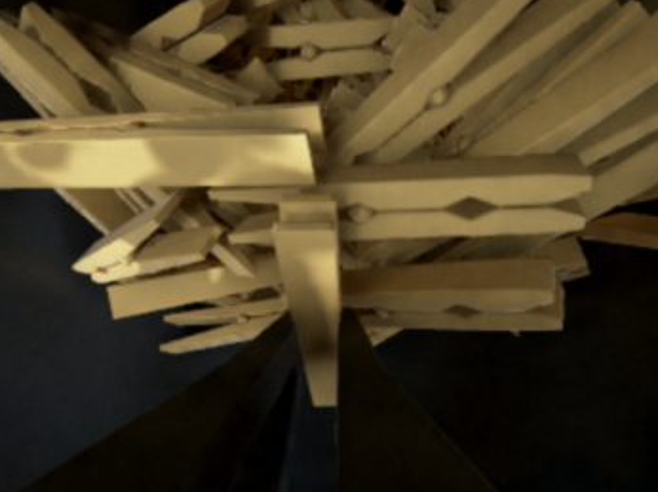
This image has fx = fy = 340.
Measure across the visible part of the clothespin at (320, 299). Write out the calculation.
Real span ≈ 1.1 cm
Endpoints: (287, 301), (341, 298)
Span in pixels = √((341 - 287)² + (301 - 298)²) = 54 px
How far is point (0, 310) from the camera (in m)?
0.110
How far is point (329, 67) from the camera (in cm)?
9.5
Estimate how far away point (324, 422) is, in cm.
15.1
